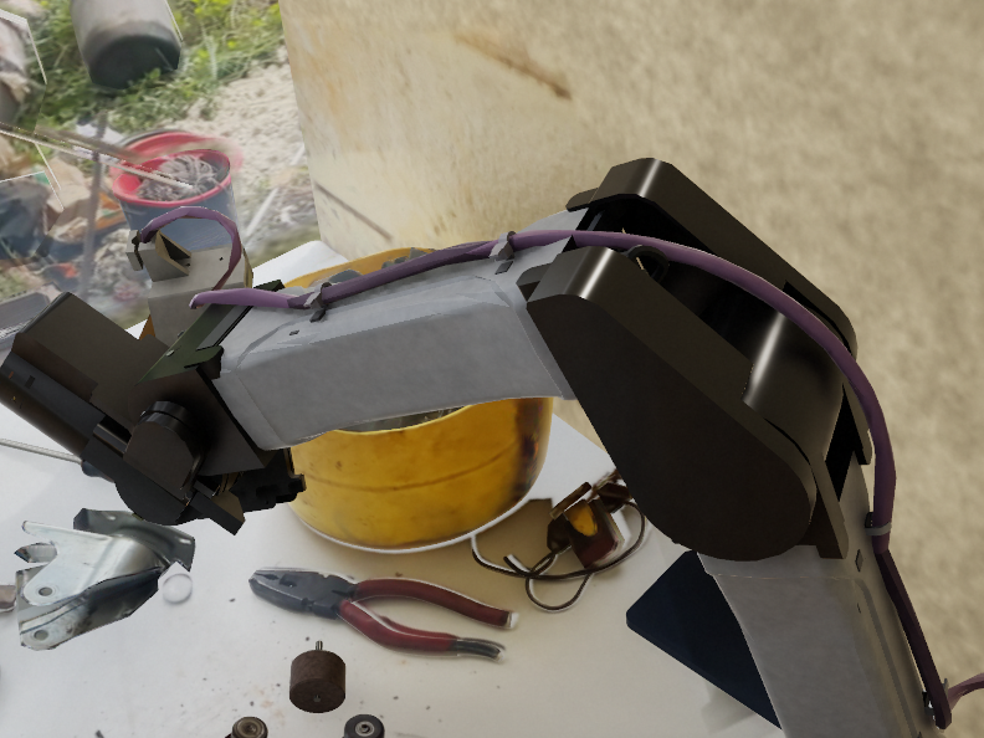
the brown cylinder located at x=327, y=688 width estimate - 4 centimeters
